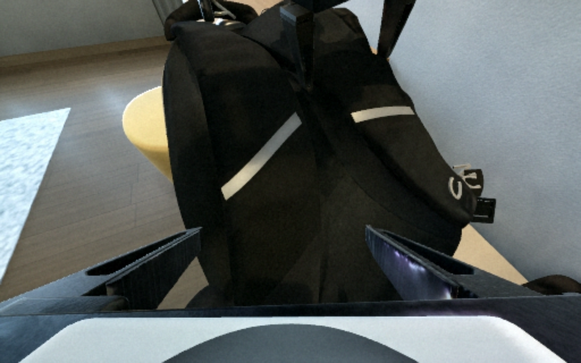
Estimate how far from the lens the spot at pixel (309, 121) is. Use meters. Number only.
0.208
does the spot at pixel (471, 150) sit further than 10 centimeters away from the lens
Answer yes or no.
Yes.
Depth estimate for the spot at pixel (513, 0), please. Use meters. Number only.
0.229
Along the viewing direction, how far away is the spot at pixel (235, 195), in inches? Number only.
4.9
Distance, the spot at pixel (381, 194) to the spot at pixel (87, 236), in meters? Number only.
1.437
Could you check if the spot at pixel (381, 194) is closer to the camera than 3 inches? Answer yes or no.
No.
